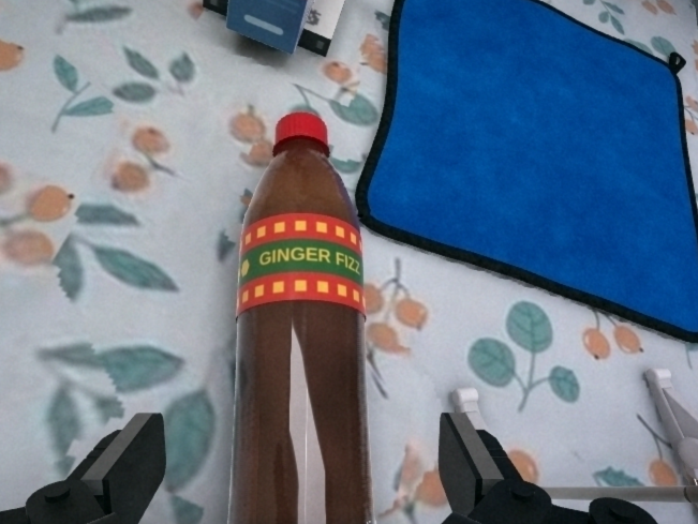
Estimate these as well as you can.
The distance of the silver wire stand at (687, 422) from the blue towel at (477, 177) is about 21 cm.
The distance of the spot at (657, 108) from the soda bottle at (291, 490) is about 47 cm.
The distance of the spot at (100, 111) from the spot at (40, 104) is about 3 cm.
